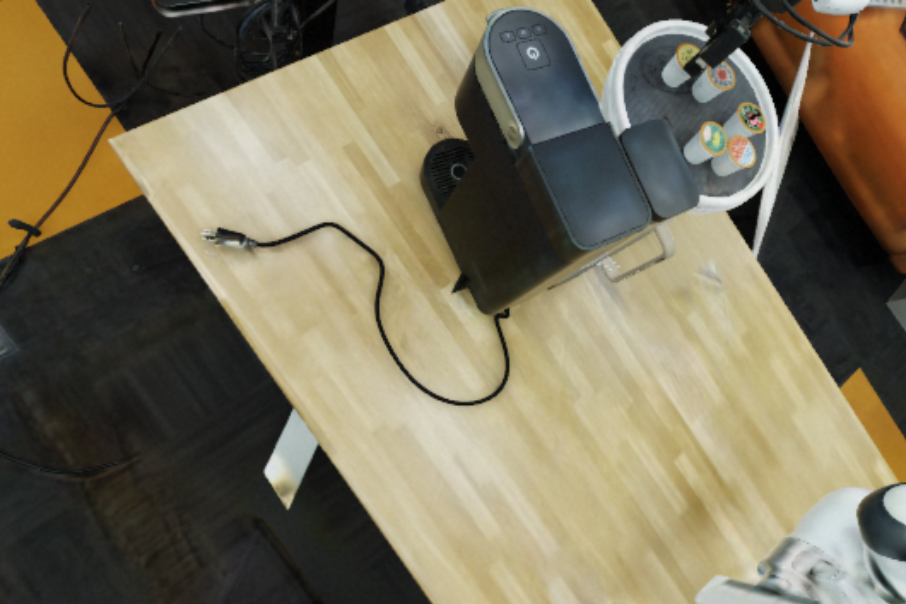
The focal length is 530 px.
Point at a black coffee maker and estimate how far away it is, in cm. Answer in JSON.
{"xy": [511, 252], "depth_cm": 70.7}
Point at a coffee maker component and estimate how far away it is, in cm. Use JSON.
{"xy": [660, 189], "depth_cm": 63.5}
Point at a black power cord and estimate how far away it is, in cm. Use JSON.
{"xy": [235, 242], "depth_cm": 75.6}
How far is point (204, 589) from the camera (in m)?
1.348
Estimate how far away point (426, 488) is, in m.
0.810
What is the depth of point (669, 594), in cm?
90.8
